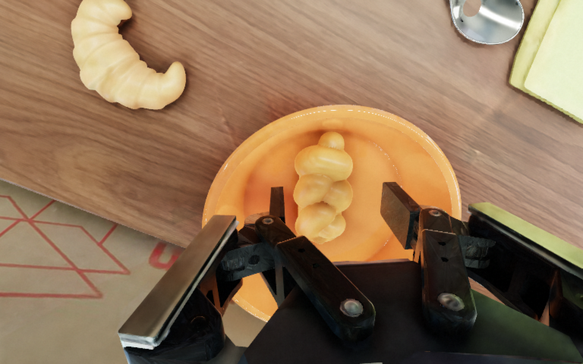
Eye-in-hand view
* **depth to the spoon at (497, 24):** 17.5 cm
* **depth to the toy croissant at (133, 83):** 16.1 cm
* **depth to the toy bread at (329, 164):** 17.7 cm
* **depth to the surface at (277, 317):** 7.9 cm
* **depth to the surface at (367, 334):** 7.0 cm
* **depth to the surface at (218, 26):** 17.0 cm
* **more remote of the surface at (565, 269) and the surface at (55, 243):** the surface at (55, 243)
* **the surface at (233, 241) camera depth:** 11.2 cm
